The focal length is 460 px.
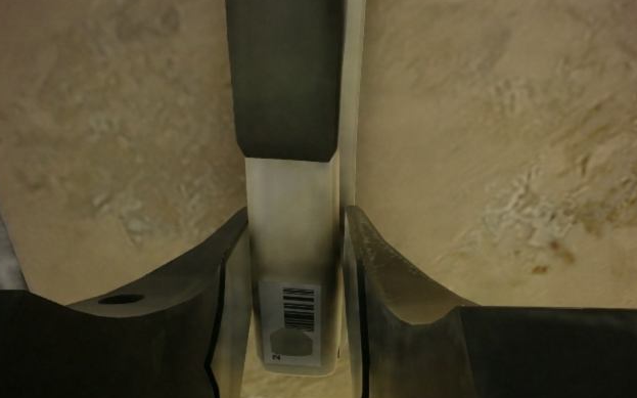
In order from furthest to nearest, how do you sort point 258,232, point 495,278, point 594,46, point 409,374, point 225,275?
1. point 495,278
2. point 594,46
3. point 258,232
4. point 225,275
5. point 409,374

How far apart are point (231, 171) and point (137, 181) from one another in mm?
39

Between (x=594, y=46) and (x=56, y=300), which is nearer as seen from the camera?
(x=594, y=46)

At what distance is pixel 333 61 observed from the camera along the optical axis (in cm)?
10.6

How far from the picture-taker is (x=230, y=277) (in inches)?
4.16

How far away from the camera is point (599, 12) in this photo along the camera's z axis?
16.7 centimetres

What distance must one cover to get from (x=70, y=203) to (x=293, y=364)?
116mm

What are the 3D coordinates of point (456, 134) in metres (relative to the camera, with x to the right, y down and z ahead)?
(0.054, -0.025, 0.180)

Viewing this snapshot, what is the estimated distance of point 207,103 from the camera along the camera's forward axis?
0.178m

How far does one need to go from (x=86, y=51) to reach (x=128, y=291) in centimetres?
12.8

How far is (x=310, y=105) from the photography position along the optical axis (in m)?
0.108

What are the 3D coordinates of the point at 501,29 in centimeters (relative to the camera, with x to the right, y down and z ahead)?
(6.7, -6.2, 16.9)

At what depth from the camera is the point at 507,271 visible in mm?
195

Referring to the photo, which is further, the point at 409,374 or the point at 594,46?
the point at 594,46

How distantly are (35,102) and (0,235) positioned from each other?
0.226ft

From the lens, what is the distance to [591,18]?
16.8cm

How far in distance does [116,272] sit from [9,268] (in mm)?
56

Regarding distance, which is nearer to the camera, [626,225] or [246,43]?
[246,43]

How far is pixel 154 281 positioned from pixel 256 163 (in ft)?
0.134

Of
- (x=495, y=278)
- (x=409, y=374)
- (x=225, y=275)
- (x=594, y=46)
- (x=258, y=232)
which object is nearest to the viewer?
(x=409, y=374)

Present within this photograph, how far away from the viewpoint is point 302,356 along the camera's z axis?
0.143 meters

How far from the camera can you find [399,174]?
18.5cm

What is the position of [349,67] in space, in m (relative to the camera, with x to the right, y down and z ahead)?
(0.010, -0.043, 0.149)
